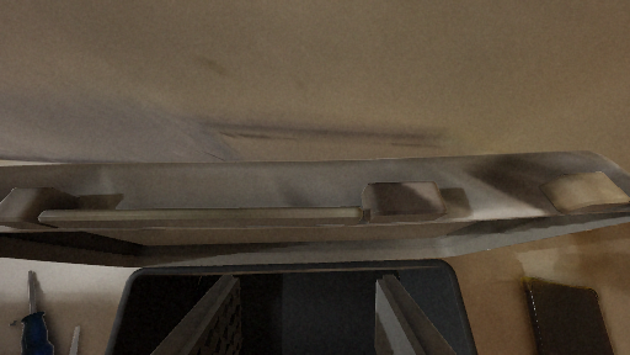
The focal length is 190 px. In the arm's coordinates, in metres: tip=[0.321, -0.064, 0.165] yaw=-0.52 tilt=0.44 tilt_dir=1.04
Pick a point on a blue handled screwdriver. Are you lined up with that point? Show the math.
Blue handled screwdriver: pixel (39, 338)
Going straight down, the gripper lands at: (311, 269)
Offset right in the picture ≈ -0.336 m
Offset up in the picture ≈ -0.085 m
Picture right, in the arm's axes = (cos(yaw), sin(yaw)) = (cos(-0.52), sin(-0.52)) = (0.868, -0.497)
Picture up, in the arm's axes = (-sin(yaw), cos(yaw)) = (0.497, 0.868)
Move = offset right × picture right + offset up × picture up = -0.336 × (0.868, -0.497) + (-0.085) × (0.497, 0.868) = (-0.334, 0.093) m
Goal = tip + move = (0.321, -0.064) + (-0.334, 0.093) = (-0.013, 0.029) m
Length of the move = √((-0.334)² + 0.093²) = 0.347 m
Lined up (within 0.02 m)? 0.347 ≥ 0.02, so no
